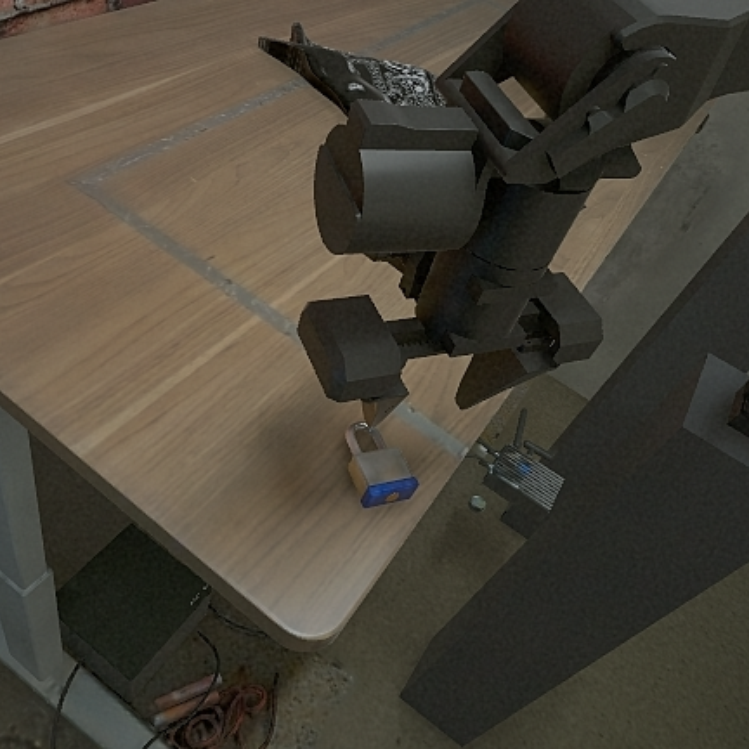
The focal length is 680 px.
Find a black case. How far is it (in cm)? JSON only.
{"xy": [117, 614], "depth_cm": 115.2}
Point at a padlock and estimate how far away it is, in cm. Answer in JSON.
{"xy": [392, 481], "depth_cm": 50.9}
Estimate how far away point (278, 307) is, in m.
0.63
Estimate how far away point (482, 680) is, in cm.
109.4
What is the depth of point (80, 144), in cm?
73.0
